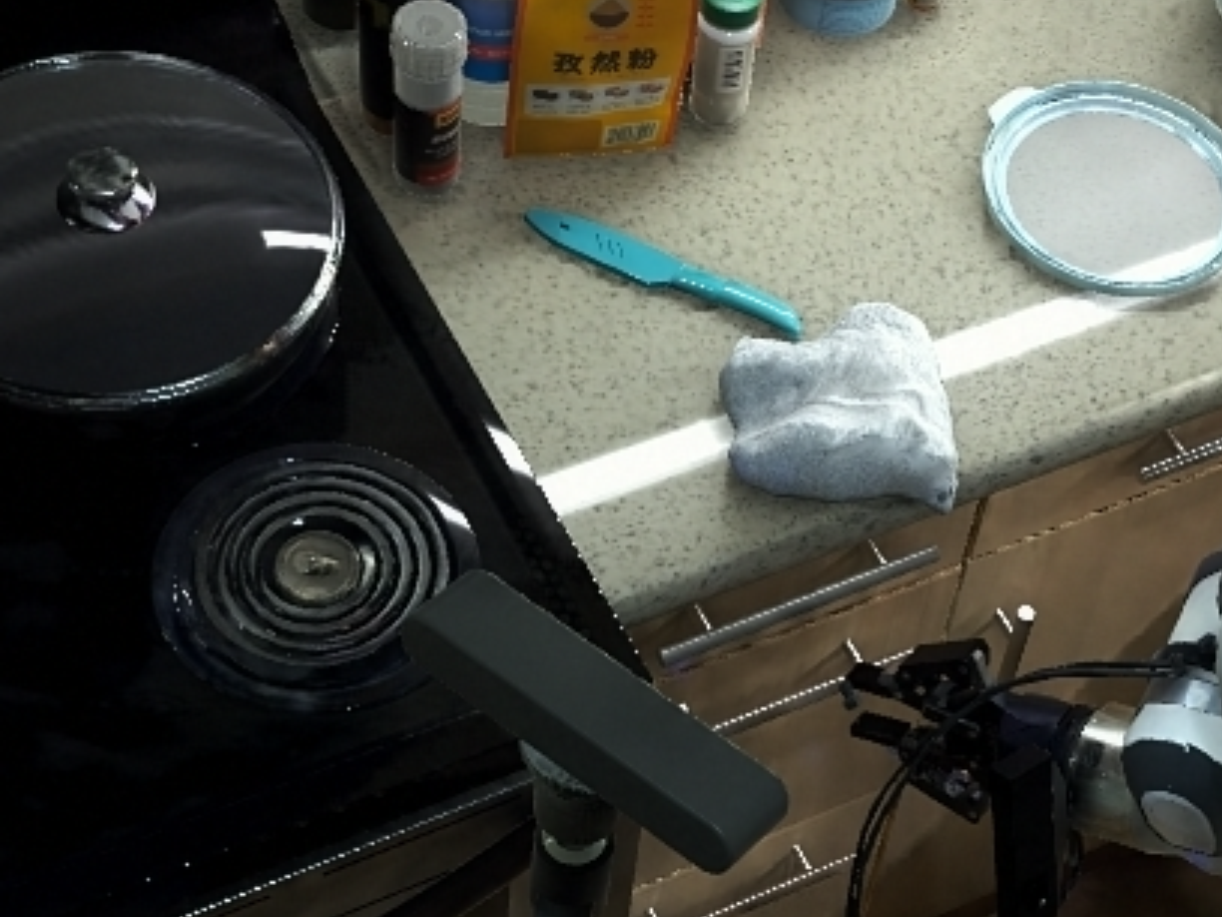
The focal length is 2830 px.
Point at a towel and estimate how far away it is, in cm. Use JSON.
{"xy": [852, 445], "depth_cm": 171.5}
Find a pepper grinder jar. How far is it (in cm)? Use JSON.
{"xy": [438, 106], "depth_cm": 179.3}
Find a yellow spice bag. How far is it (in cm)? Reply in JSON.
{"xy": [606, 37], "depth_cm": 180.9}
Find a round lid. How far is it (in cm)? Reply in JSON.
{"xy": [1061, 163], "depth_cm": 194.4}
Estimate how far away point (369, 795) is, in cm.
155.1
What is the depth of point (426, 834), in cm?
161.1
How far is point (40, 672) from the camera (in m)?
1.579
